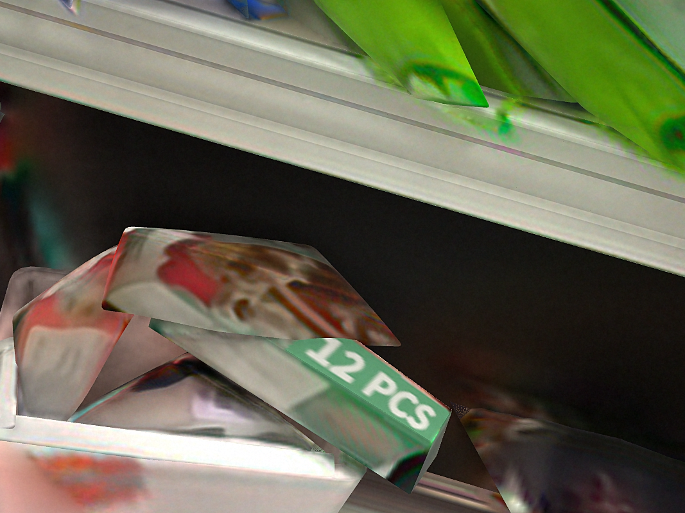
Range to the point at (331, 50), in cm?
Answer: Approximately 63.8 cm
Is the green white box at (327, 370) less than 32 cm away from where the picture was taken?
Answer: No
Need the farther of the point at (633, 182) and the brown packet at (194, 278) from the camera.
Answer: The brown packet at (194, 278)
